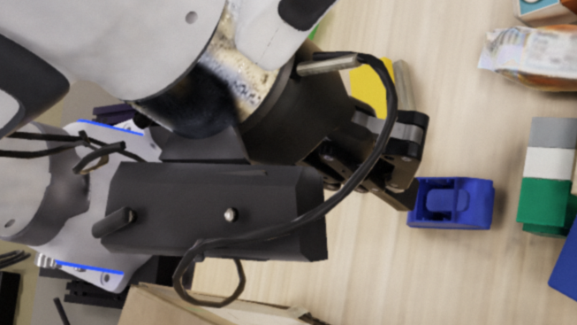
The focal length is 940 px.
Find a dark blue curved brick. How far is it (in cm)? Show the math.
Pixel: (471, 197)
Edge pixels: (449, 229), (451, 177)
Apparent span = √((451 − 449)² + (229 − 177)²) = 52 px
Real span ≈ 3.7 cm
Depth = focal length × real span / apparent span = 940 × 3.7 / 52 = 66.9 cm
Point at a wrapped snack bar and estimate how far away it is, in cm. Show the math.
Pixel: (547, 71)
Edge pixels: (575, 24), (575, 91)
Apparent span = 91 − 24 = 67 px
Real span ≈ 4.1 cm
Depth = focal length × real span / apparent span = 940 × 4.1 / 67 = 57.5 cm
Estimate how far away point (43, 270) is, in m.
1.079
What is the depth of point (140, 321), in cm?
58.1
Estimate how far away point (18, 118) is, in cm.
42.5
